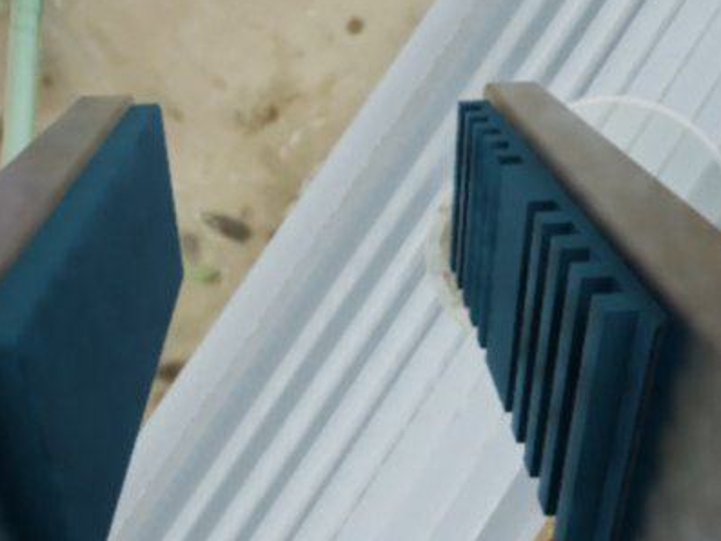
Of pixel <654, 91> and pixel <44, 162>, which one is farther from the camera?
pixel <654, 91>
what is distance of the pale green rod near <19, 122> to the camera
20.3 centimeters
Based on this photo, what's the distance between the pale green rod near <19, 122> and pixel <396, 394>?
12.7 centimeters
Please determine whether pixel <404, 296> is closer to the camera than pixel <79, 169>. Reply YES or NO.
NO
Which sits in front relative to the camera, pixel <518, 429> or pixel <396, 394>?
pixel <518, 429>
What's the distance from my viewpoint to pixel <422, 144>?
20.2 centimeters
What is the Euclidean distance between pixel <44, 162> and pixel <422, 144>?
15.0 centimeters
